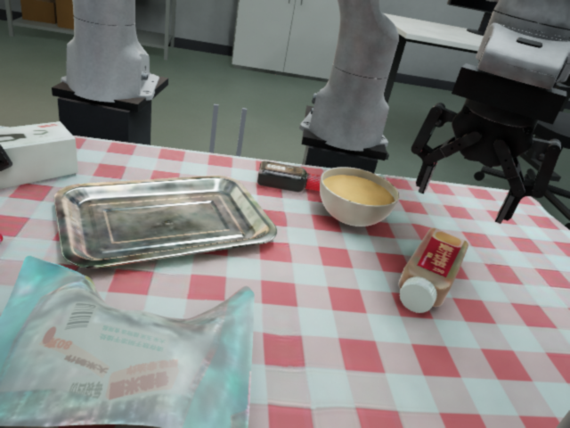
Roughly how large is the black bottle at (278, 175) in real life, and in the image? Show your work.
Physical span ≈ 7.8 cm
Edges: (258, 172), (307, 181)
Span in pixels = sqrt((307 - 258)^2 + (181 - 172)^2) = 50 px
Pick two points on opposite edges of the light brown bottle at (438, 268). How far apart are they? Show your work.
Physical span ≈ 5.6 cm
Edges: (412, 255), (455, 277)
Span in pixels = sqrt((455 - 412)^2 + (277 - 255)^2) = 48 px
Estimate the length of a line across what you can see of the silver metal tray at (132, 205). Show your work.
Physical span ≈ 25.5 cm
Edges: (58, 230), (256, 201)
Span in pixels = sqrt((256 - 58)^2 + (230 - 201)^2) = 200 px
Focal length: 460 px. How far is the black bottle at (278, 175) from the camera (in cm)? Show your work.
Depth = focal length * physical span / span in pixels = 460 * 7.8 / 50 = 71.8 cm
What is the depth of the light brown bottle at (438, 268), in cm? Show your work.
Depth = focal length * physical span / span in pixels = 460 * 5.6 / 48 = 53.7 cm
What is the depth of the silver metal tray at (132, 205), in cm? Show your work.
Depth = focal length * physical span / span in pixels = 460 * 25.5 / 200 = 58.6 cm
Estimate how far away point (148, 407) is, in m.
0.337
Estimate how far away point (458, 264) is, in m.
0.571
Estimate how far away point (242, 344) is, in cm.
40.3
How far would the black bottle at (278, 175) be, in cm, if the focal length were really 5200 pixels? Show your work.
Depth = focal length * physical span / span in pixels = 5200 * 7.8 / 50 = 811.2 cm
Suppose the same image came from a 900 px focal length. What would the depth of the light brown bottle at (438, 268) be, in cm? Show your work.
Depth = focal length * physical span / span in pixels = 900 * 5.6 / 48 = 105.0 cm
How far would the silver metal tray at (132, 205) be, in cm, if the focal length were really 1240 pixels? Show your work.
Depth = focal length * physical span / span in pixels = 1240 * 25.5 / 200 = 158.1 cm
